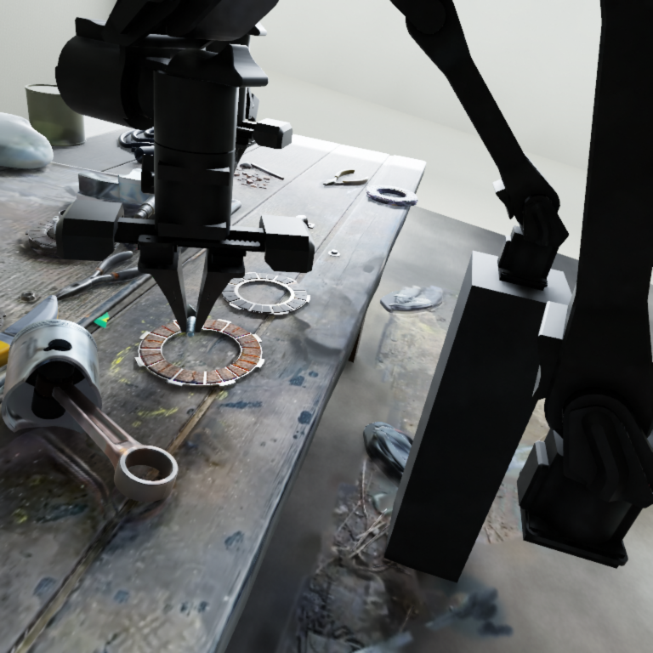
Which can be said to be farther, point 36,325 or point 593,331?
point 36,325

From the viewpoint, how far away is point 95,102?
1.251 ft

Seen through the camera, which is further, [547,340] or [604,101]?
[547,340]

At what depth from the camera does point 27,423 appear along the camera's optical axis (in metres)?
0.372

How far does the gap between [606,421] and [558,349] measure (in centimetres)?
4.5

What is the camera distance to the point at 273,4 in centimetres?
35.2

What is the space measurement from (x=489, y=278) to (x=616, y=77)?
51.5 cm

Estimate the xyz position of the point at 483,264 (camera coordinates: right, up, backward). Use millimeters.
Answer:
(234, 93, -803)

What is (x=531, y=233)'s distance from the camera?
70.2 cm

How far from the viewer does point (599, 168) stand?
0.888 ft

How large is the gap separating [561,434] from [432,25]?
50.2cm

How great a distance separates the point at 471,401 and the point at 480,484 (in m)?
0.161

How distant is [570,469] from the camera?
31.9 centimetres

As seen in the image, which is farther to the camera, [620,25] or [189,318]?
[189,318]

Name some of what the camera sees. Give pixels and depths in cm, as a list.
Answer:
- pliers (127, 255): 61.0 cm
- brown friction clutch disc (149, 347): 47.5 cm
- grey clutch plate (296, 303): 58.5 cm
- silver piston (68, 365): 37.0 cm

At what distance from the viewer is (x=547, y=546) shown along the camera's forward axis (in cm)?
35.9

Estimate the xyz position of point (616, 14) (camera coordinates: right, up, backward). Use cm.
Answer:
(13.1, 14.1, -24.4)

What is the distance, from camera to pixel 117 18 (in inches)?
12.87
